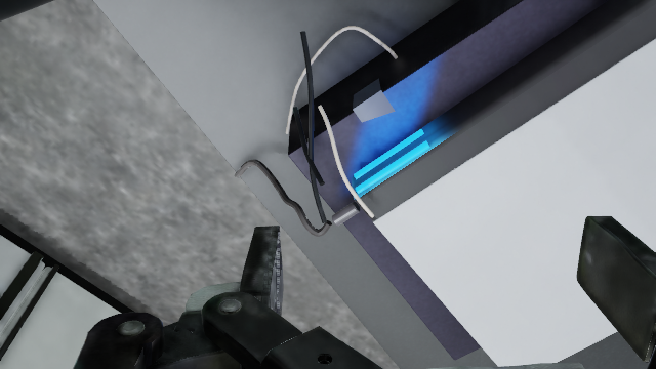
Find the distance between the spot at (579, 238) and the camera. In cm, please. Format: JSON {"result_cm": 47.1}
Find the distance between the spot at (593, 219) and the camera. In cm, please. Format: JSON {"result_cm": 15.2}
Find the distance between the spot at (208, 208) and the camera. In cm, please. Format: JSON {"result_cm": 153.5}
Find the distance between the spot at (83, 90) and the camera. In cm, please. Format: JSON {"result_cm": 135.7}
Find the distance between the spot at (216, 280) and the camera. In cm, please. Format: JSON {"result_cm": 165.6}
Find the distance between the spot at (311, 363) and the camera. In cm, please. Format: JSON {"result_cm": 8.9}
